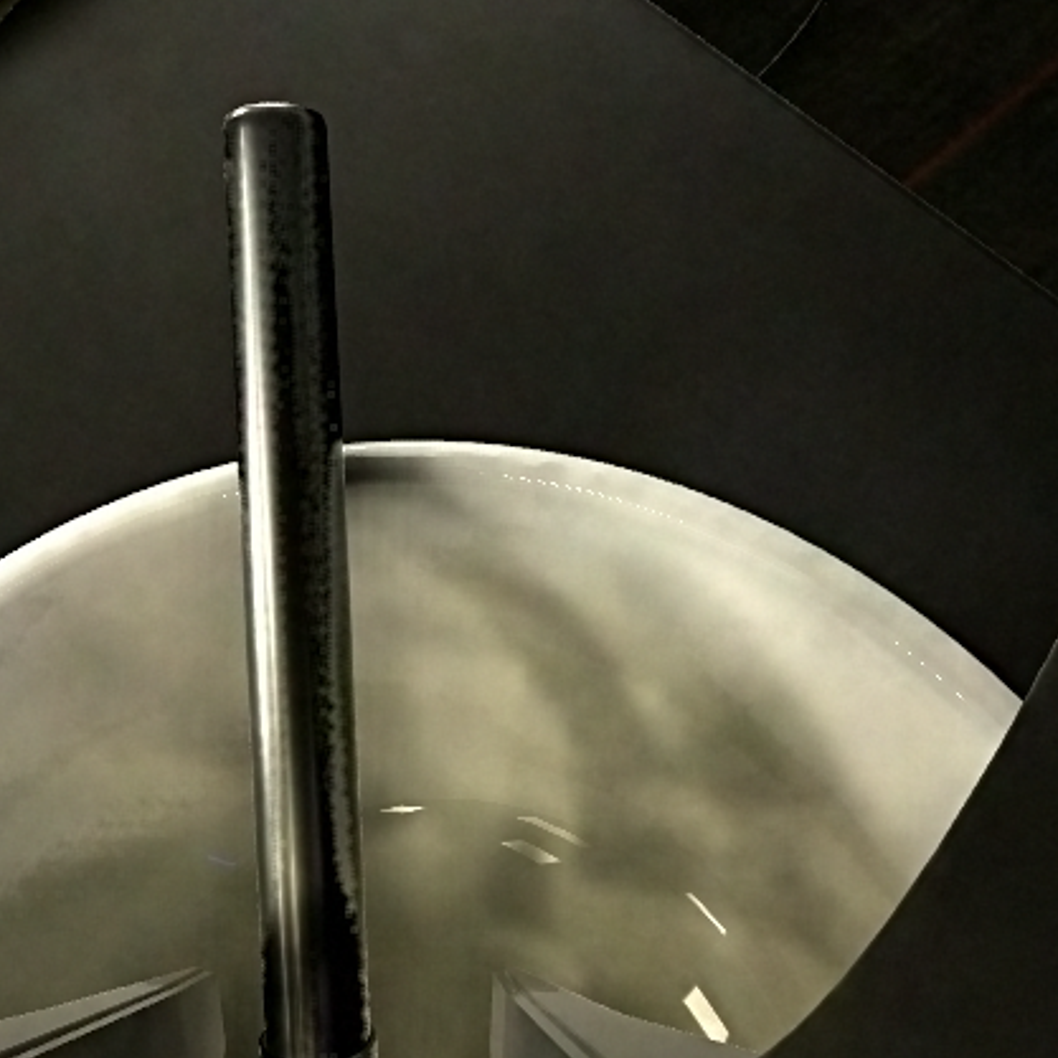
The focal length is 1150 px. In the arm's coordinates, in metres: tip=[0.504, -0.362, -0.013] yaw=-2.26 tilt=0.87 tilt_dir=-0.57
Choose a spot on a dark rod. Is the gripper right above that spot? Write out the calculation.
Dark rod: pixel (277, 298)
Where the gripper would land: (396, 1005)
Offset right in the picture ≈ 0.002 m
Offset up in the picture ≈ 0.053 m
Picture right, in the arm's axes = (cos(yaw), sin(yaw)) = (cos(-2.26), sin(-2.26)) = (-0.636, -0.772)
Picture up, in the arm's axes = (-sin(yaw), cos(yaw)) = (0.772, -0.636)
Move = offset right * picture right + offset up * picture up = 0.002 * (-0.636, -0.772) + 0.053 * (0.772, -0.636) = (0.040, -0.035) m
New position = tip + move = (0.504, -0.362) + (0.040, -0.035) = (0.544, -0.397) m
Distance to move = sqrt(0.040^2 + (-0.035)^2) = 0.053 m
Lined up (within 0.02 m)? 0.053 >= 0.02, so no
